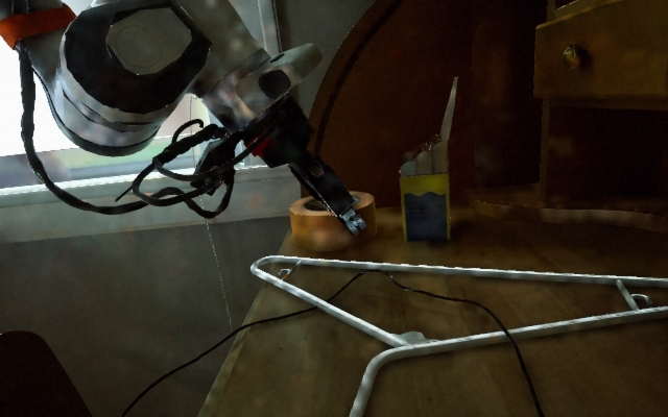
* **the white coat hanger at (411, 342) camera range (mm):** 269
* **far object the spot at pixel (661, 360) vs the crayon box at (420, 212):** crayon box at (420, 212)
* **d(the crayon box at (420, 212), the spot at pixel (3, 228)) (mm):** 806
